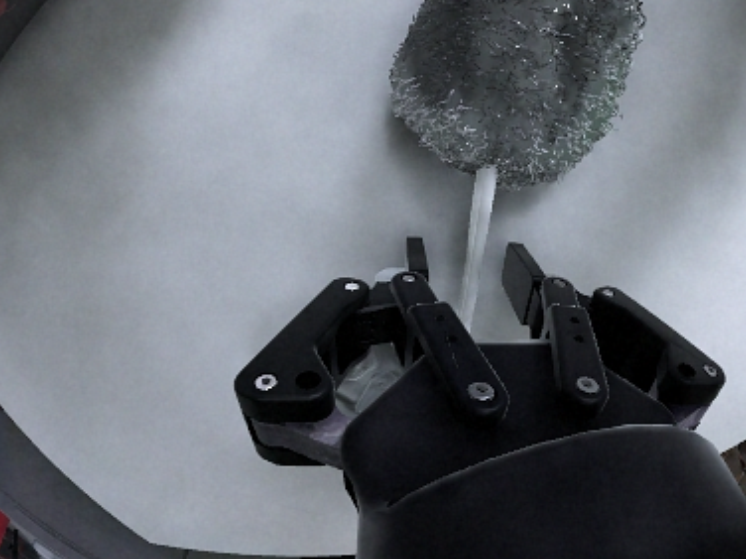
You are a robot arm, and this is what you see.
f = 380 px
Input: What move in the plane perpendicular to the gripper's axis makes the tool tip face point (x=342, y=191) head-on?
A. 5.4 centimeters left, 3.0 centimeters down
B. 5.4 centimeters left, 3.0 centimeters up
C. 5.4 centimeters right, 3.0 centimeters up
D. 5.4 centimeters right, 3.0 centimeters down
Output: B
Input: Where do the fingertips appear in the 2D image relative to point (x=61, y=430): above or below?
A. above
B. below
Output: A
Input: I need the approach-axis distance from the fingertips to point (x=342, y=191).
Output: 0.6 centimeters
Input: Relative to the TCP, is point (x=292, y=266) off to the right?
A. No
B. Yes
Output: A
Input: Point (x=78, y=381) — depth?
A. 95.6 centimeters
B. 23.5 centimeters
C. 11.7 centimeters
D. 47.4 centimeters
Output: B
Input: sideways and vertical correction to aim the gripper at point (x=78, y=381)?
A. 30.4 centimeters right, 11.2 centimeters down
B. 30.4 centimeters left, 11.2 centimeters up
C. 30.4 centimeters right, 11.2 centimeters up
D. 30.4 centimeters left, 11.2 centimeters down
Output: D
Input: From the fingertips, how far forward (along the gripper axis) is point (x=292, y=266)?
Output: 0.7 centimeters
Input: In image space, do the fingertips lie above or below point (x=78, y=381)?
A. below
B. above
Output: B
